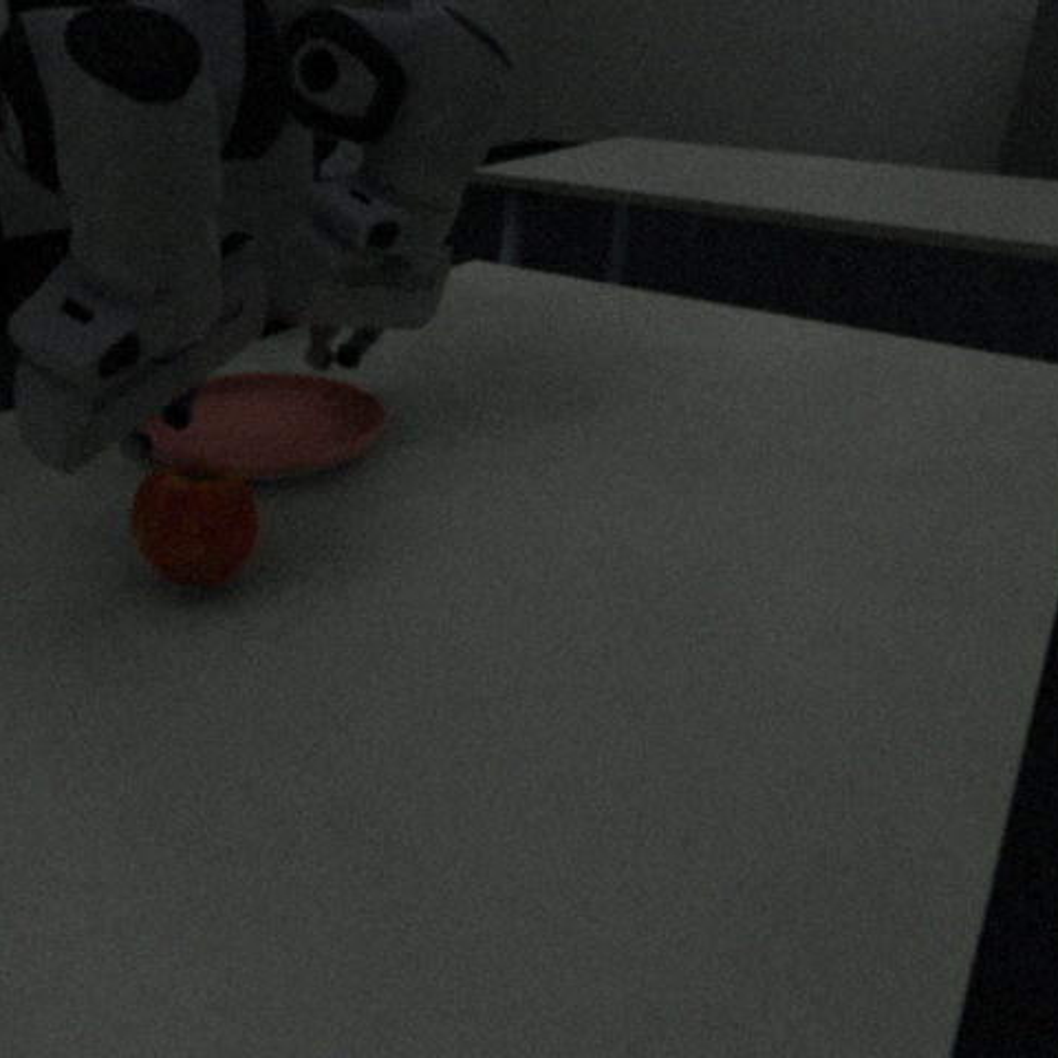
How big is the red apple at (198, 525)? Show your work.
Physical size ≈ 7.4 cm
Edges: (130, 525), (259, 525)
Apparent size = 259 − 130 = 129 px
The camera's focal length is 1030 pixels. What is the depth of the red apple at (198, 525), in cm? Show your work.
Distance = focal length × physical size / apparent size = 1030 × 7.4 / 129 = 59.1 cm
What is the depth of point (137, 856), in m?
0.434
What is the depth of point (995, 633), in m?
0.610
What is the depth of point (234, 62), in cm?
62.7
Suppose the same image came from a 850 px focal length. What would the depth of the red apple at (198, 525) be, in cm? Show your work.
Distance = focal length × physical size / apparent size = 850 × 7.4 / 129 = 48.8 cm
